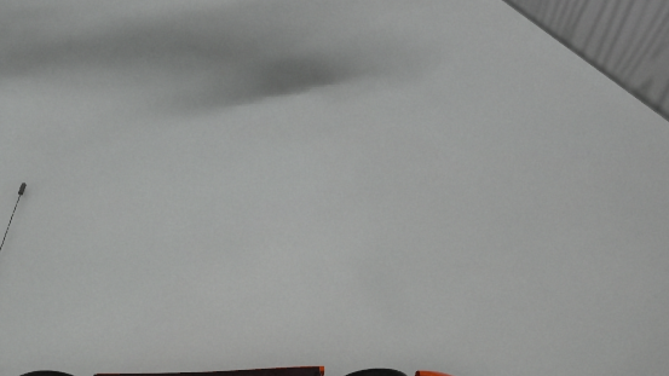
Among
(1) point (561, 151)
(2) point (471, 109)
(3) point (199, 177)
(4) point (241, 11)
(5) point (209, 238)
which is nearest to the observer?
(5) point (209, 238)

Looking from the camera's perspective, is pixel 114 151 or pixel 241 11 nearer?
pixel 114 151

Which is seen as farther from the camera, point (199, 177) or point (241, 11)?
point (241, 11)

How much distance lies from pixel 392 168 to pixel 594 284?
10.6cm

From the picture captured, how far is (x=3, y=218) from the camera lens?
10.95 inches

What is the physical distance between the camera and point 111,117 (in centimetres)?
33.2

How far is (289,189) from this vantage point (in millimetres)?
301

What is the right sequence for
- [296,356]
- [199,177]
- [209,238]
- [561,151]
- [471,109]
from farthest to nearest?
[471,109]
[561,151]
[199,177]
[209,238]
[296,356]

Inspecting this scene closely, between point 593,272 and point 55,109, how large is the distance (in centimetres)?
27.5

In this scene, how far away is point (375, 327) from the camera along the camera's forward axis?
0.249 meters

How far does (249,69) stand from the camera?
1.216ft

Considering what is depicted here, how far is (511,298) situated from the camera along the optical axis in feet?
0.863

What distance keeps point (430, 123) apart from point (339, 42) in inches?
3.60

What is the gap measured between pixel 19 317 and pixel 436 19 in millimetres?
307

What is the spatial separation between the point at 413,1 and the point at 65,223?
0.277 m

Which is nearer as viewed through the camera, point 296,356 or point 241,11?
point 296,356

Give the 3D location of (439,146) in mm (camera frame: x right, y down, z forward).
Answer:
(54, -21, 330)

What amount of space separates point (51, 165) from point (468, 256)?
0.653 ft

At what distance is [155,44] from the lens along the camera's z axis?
1.261 ft

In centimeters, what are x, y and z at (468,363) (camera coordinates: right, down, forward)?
(5.0, 6.6, 24.0)

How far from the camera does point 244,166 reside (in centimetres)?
31.1

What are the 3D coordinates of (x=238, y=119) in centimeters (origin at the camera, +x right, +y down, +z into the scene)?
(-5.0, -3.6, 33.7)

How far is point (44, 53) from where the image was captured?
370 millimetres
